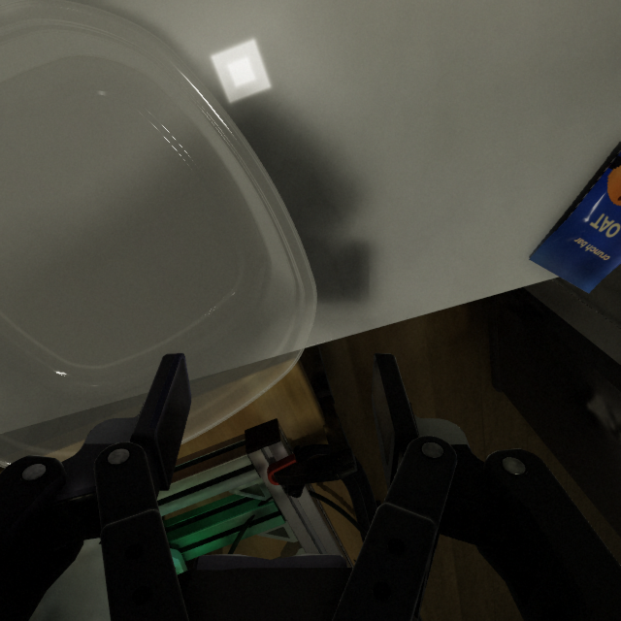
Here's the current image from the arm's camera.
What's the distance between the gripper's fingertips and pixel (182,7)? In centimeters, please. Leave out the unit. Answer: 14.3
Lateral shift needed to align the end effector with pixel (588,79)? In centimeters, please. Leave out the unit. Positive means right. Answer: +13.5
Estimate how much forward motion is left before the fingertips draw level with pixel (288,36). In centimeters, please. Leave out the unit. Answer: 9.4
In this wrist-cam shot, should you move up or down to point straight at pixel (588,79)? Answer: up
